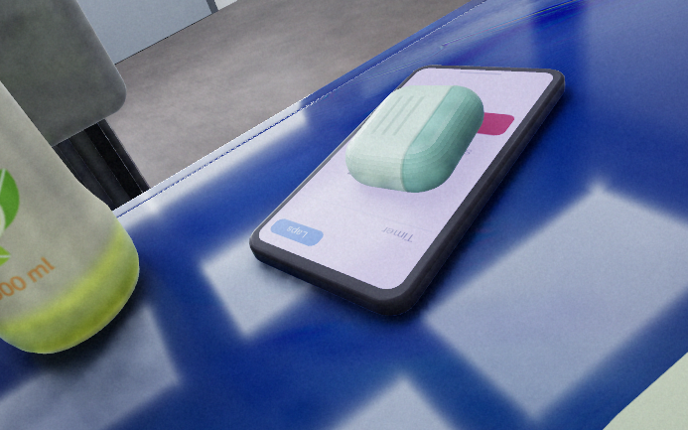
The estimated depth of the pale green earbud case seen at 426,134 from the camera is 19.7 centimeters.
Comparing point 607,401 with point 171,271, the object at greater depth is point 171,271.
The estimated distance from the pale green earbud case seen at 426,134 to point 412,101 is 2.7 centimeters.
Relative to the camera, point 94,395 sits at a depth of 17.9 centimeters.
